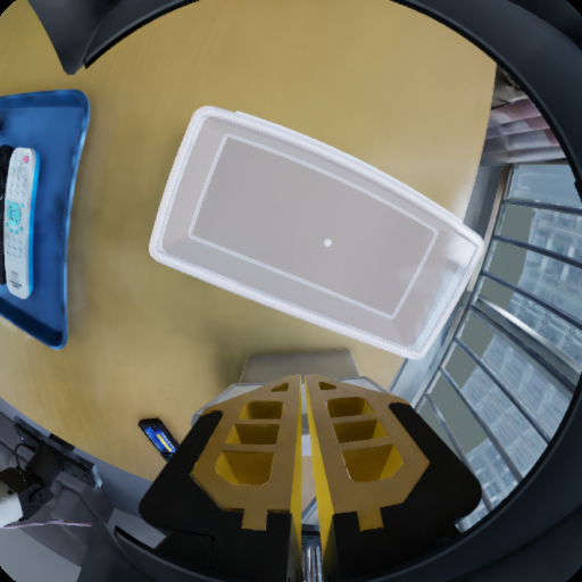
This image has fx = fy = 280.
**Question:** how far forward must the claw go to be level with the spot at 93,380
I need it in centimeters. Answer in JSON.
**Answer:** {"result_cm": 11.3}

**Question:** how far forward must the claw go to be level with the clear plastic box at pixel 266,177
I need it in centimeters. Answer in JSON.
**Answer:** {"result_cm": 7.5}

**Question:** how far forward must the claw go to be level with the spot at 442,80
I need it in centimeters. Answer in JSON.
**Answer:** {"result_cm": 14.1}

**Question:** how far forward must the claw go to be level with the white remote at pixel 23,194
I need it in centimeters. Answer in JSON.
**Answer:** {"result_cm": 11.3}

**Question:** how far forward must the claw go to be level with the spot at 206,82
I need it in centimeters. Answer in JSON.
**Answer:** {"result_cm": 14.2}

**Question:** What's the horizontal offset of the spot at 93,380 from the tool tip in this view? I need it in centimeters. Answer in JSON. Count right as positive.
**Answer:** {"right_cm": -23.2}

